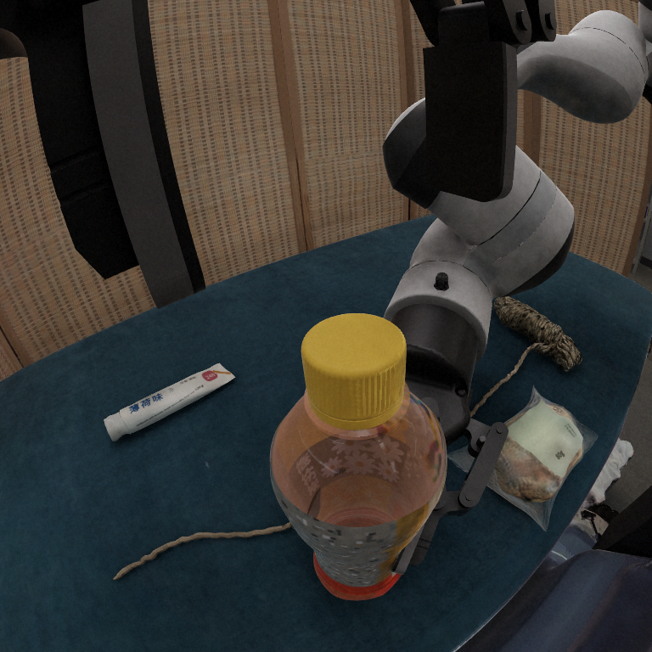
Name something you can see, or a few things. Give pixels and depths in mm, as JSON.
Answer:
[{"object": "beige cord", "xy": [249, 534], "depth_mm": 243}, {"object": "plastic drink bottle", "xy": [352, 525], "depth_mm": 86}, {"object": "white toothpaste tube", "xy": [157, 407], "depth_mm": 353}]

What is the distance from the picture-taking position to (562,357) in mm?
360

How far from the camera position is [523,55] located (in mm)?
178

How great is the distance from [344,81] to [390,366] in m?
1.12

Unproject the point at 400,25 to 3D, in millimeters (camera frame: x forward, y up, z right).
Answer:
(810, 1096, 271)

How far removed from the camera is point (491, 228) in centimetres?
21.6

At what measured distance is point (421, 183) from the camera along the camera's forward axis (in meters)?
0.22

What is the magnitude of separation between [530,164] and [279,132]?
0.84 meters

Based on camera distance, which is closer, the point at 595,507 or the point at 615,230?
the point at 595,507

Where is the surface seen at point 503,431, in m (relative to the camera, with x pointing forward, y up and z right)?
(0.173, -0.065, 0.109)

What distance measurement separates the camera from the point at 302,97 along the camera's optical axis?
2.674 feet

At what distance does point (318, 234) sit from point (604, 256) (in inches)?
44.60

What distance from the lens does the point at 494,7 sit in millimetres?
37

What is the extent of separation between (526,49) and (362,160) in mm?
938

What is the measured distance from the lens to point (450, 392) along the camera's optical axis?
201 millimetres

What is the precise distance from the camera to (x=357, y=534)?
0.09 meters

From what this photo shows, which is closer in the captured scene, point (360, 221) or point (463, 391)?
point (463, 391)

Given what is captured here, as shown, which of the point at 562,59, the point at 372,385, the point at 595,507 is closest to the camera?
the point at 372,385
